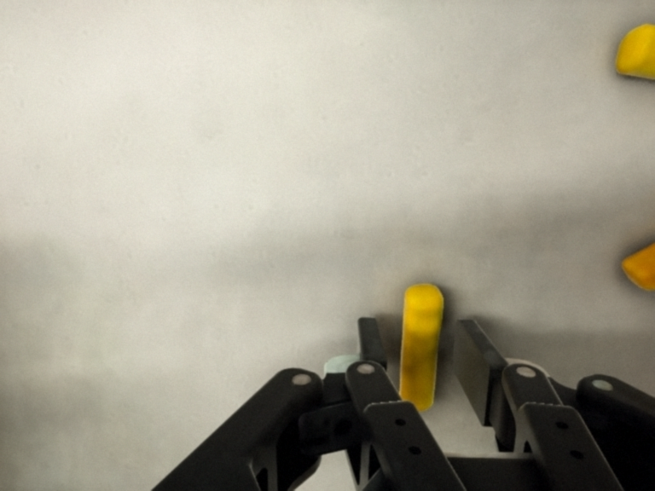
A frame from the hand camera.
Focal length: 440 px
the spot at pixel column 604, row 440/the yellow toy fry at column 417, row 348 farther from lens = yellow toy fry at column 417, row 348
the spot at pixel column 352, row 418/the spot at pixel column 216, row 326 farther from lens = spot at pixel column 216, row 326
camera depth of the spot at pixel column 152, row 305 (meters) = 0.180
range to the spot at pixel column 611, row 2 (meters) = 0.147
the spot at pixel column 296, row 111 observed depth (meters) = 0.159
